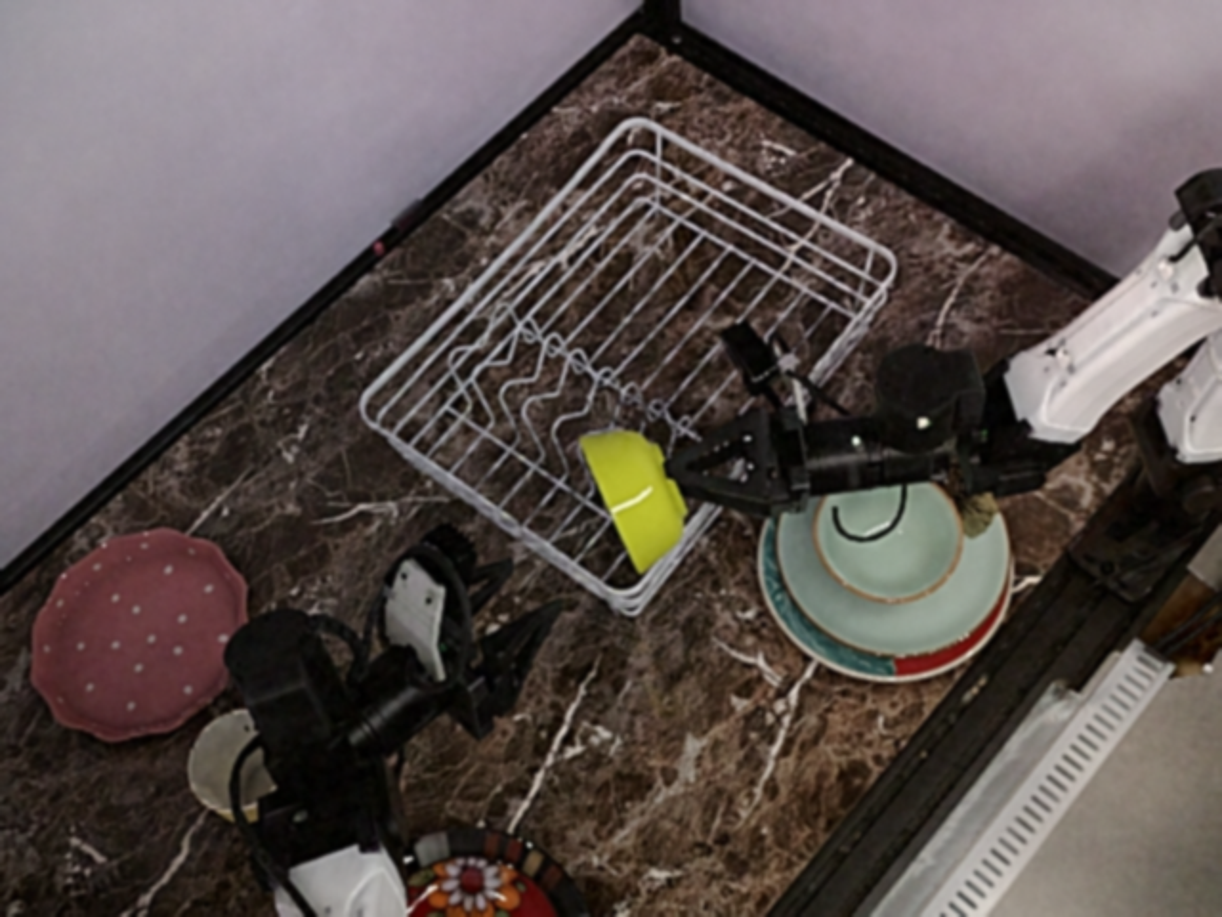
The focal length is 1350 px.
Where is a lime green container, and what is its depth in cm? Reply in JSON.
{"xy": [636, 469], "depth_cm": 97.8}
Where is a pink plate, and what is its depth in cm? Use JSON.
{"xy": [176, 614], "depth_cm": 121.1}
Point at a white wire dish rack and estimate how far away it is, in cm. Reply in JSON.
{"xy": [604, 591], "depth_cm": 110.9}
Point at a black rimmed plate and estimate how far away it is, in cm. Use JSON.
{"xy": [526, 854], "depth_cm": 107.1}
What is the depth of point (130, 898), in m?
1.109
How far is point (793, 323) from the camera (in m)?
1.307
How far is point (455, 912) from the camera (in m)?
1.066
